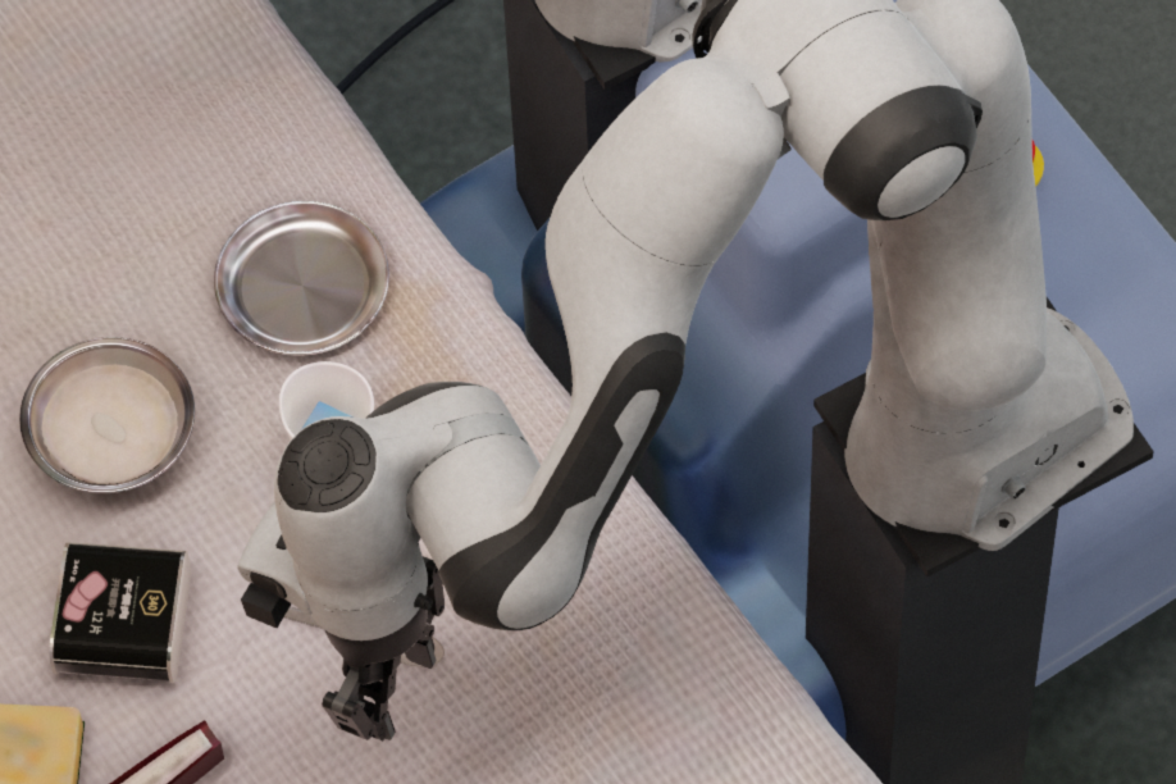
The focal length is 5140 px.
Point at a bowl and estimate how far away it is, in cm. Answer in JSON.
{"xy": [59, 425], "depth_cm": 398.2}
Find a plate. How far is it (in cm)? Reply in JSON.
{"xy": [337, 286], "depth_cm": 404.9}
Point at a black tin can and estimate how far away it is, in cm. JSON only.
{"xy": [104, 669], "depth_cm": 388.8}
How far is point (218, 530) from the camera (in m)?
3.966
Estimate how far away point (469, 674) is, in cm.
390.7
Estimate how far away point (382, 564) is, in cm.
351.0
